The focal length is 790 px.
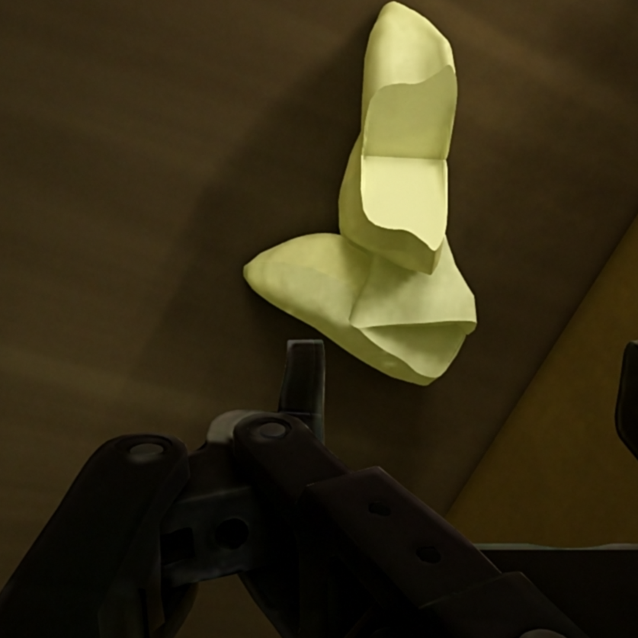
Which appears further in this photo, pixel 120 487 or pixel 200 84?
pixel 200 84

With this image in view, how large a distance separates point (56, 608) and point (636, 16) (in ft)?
0.870

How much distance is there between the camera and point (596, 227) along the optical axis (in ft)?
1.000

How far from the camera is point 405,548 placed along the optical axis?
0.291ft

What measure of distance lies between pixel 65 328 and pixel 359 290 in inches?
3.98

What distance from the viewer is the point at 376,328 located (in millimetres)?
251

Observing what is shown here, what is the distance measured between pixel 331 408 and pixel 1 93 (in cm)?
16.4

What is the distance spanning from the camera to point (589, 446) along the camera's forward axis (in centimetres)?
29.4

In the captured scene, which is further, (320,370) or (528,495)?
(528,495)

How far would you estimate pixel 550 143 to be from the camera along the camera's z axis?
282 mm

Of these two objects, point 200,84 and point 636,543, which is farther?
point 636,543

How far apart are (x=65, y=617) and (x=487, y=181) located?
0.232m

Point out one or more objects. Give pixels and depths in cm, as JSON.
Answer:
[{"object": "yellow cloth", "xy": [384, 240], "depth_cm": 22.0}]

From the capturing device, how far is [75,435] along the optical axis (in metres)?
0.288

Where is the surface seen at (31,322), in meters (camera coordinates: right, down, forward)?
(-0.096, 0.001, 0.263)

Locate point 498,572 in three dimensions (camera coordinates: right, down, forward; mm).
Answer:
(19, 27, 85)

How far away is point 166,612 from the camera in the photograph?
0.370 feet

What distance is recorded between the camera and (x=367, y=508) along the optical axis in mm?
95
